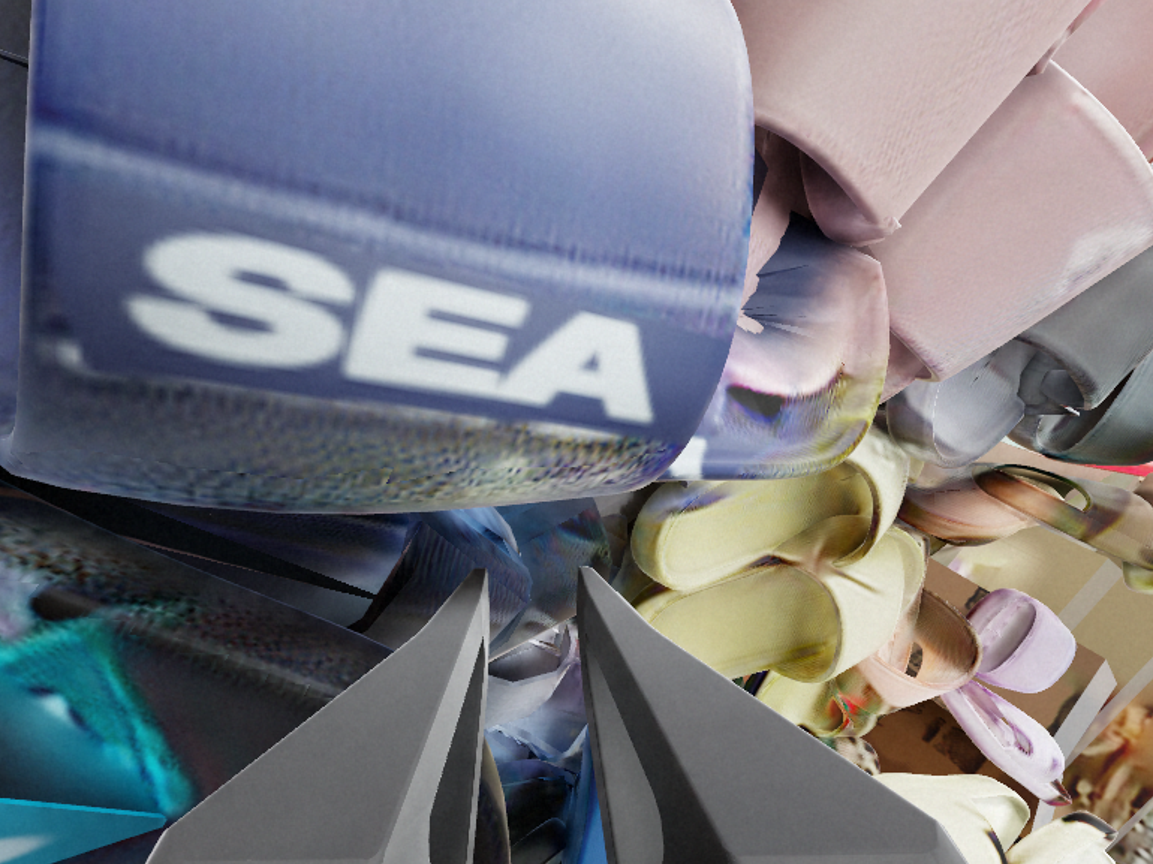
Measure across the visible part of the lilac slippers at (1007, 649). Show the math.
True span ≈ 9.3 cm
Endpoints: (979, 678), (1048, 609)
Span in the image = √((1048 − 979)² + (678 − 609)²) = 98 px
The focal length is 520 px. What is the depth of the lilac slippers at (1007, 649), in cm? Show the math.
Depth = focal length × true span / span in the image = 520 × 9.3 / 98 = 49.3 cm
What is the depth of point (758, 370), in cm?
15.6
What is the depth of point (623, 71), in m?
0.071
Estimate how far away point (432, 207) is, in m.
0.061
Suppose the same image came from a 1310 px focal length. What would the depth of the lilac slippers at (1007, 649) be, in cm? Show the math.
Depth = focal length × true span / span in the image = 1310 × 9.3 / 98 = 124.3 cm
